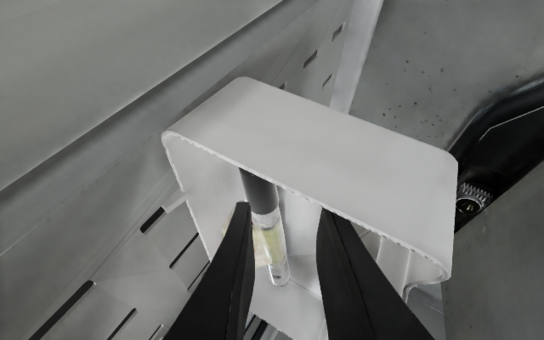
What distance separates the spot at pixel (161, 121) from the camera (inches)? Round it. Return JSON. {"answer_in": 3}
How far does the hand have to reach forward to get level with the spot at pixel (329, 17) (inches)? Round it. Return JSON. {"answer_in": 5}
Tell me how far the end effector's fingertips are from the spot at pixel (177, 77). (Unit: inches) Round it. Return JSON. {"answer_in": 2}
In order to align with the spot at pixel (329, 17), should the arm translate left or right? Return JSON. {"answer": "right"}
